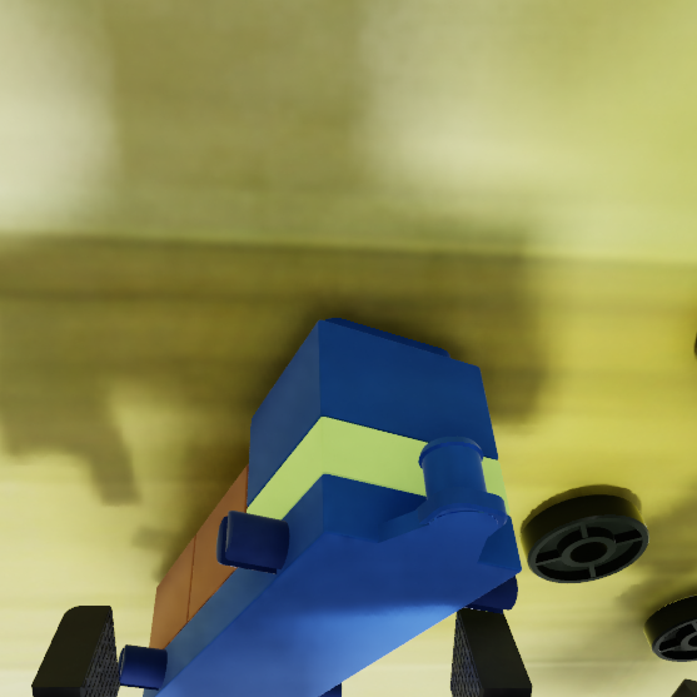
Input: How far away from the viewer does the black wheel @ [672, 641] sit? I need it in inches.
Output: 8.1 in
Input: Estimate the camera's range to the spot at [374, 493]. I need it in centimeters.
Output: 9.9 cm
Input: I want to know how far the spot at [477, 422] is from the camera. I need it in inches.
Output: 4.6 in
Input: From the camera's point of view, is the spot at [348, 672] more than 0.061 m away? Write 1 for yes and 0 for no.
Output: 1
